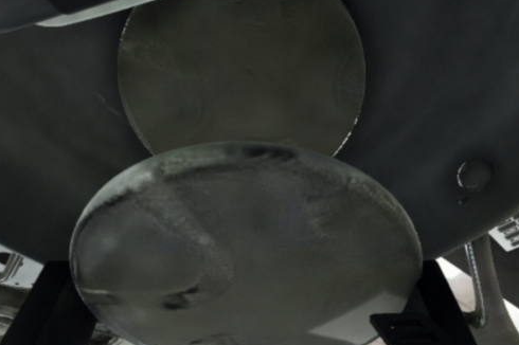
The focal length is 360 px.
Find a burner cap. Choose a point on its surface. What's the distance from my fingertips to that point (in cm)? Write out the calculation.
Where the fingertips would meet: pixel (245, 249), depth ≈ 10.4 cm
Burner cap: pixel (302, 265), depth ≈ 7.7 cm
Ahead = object depth - fingertip depth = 7.7 - 10.4 = -2.7 cm
Right of the fingertips ≈ 1.3 cm
Down from the fingertips ≈ 0.1 cm
Total distance = √(ahead² + right² + down²) = √((-2.7)² + 1.3² + 0.1²) = 3.0 cm
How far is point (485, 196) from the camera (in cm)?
12.4
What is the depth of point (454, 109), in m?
0.129
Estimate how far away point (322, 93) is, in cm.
12.1
